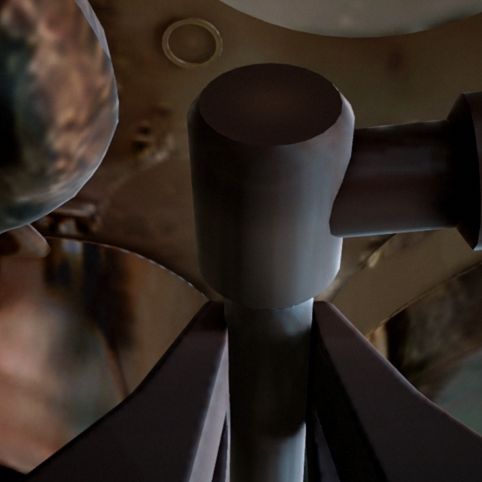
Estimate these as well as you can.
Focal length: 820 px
Based on this wrist cam shot, is the washer left of where the TCP is now? (yes/no) Yes
Approach-axis distance from fingertips to the washer, please. 0.257 m more.
